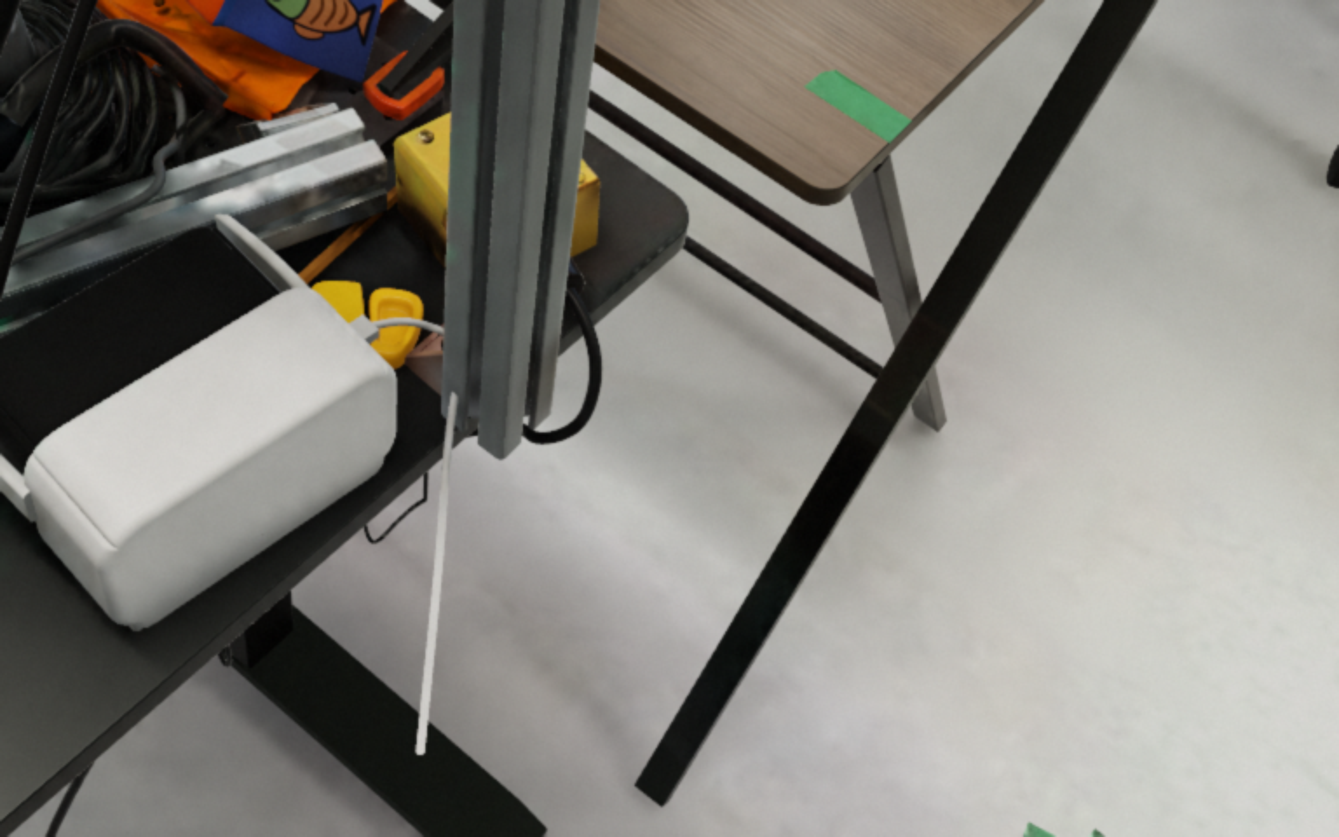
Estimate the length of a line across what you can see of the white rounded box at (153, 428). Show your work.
Physical size ≈ 15.5 cm
Opposite edges: (25, 516), (332, 307)
Size in pixels = √((332 - 25)² + (516 - 307)²) = 371 px
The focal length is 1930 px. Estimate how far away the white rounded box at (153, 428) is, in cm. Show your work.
Distance from the camera = focal length · physical size / size in pixels = 1930 · 15.5 / 371 = 80.6 cm
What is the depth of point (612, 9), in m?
1.124
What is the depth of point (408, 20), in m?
1.055
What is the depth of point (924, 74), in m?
1.125
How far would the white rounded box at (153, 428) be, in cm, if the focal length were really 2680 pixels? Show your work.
Distance from the camera = focal length · physical size / size in pixels = 2680 · 15.5 / 371 = 112.0 cm
